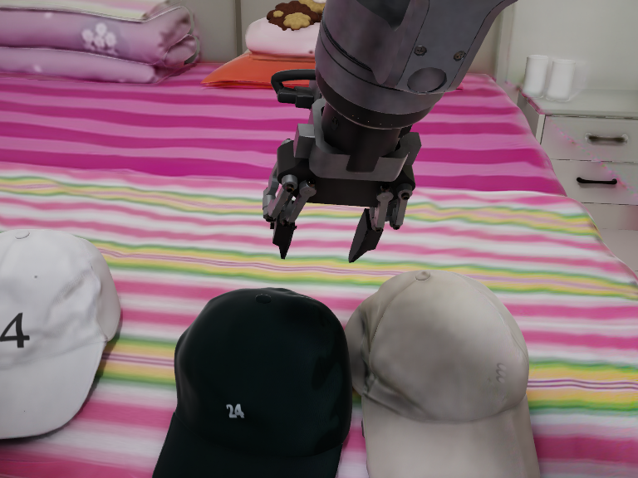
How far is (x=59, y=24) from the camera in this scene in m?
1.83

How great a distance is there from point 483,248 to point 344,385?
42.3 cm

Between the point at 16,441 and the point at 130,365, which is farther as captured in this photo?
the point at 130,365

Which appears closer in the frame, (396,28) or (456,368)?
(396,28)

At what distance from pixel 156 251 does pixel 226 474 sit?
438 mm

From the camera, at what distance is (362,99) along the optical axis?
0.29 metres

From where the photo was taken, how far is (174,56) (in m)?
1.93

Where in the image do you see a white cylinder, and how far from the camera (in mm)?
(534, 71), 2106 mm

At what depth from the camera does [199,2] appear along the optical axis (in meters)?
2.16

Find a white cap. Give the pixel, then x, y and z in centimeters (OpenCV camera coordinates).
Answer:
[14,287], at (-30.9, 4.9, 58.0)

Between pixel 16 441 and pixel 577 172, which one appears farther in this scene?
pixel 577 172

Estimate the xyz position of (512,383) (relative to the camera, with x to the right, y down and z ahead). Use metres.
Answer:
(0.176, 0.132, 0.521)

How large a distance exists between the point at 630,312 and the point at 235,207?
61.9cm

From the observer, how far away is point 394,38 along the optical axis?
239 millimetres

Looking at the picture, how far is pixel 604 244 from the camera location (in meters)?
0.90

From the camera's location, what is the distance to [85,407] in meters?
0.57

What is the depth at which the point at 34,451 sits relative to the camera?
0.52 meters

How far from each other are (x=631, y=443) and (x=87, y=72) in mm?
1845

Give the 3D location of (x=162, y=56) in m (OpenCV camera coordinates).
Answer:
(-0.519, -0.604, 1.897)
